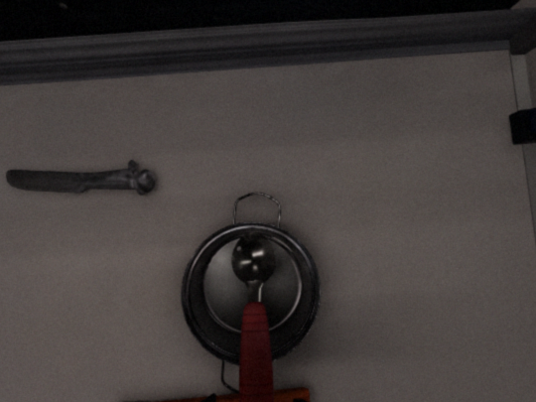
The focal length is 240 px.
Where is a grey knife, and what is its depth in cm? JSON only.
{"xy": [81, 183], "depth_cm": 20.1}
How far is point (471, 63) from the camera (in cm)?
21.4
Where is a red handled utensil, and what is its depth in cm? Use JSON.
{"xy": [255, 373], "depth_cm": 15.7}
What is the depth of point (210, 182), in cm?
20.6
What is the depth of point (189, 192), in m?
0.206
